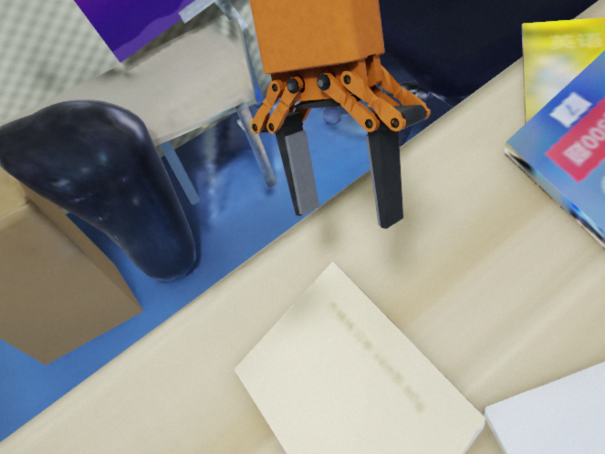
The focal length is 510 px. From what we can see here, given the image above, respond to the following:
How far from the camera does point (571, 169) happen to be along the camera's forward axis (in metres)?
0.488

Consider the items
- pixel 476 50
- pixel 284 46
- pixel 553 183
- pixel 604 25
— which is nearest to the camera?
pixel 284 46

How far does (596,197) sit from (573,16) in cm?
74.4

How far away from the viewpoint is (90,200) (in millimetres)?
1096

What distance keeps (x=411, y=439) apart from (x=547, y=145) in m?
0.320

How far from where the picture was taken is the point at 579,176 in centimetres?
48.1

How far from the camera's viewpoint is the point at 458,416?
0.380 meters

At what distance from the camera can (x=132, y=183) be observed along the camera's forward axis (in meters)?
1.111

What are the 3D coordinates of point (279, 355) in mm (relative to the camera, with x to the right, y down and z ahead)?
(-20, 111, 439)

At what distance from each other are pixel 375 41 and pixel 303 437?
0.293 meters

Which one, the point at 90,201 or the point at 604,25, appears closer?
the point at 604,25

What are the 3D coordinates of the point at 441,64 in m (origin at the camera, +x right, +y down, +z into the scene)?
(0.283, -0.333, 1.034)

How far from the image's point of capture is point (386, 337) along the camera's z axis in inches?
16.82

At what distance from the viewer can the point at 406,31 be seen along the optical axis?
111.3 centimetres

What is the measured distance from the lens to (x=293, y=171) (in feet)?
1.260

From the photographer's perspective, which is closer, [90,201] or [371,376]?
[371,376]

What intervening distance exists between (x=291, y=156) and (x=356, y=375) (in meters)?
0.184
